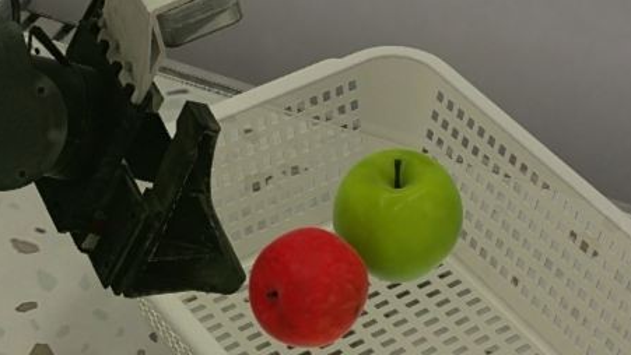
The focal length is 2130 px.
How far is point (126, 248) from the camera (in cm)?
101.6
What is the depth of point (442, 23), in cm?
143.5
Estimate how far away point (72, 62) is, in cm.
106.7
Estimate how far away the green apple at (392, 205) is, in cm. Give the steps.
True size ≈ 7.9 cm
Opposite edges: (357, 162), (440, 262)
Size in the image = √((440 - 357)² + (262 - 162)²) = 130 px
Depth = focal length × true size / size in the image = 2130 × 7.9 / 130 = 129.4 cm
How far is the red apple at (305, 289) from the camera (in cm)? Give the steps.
True size ≈ 7.1 cm
Opposite edges: (264, 331), (349, 246)
Size in the image = √((349 - 264)² + (331 - 246)²) = 120 px
Depth = focal length × true size / size in the image = 2130 × 7.1 / 120 = 126.0 cm
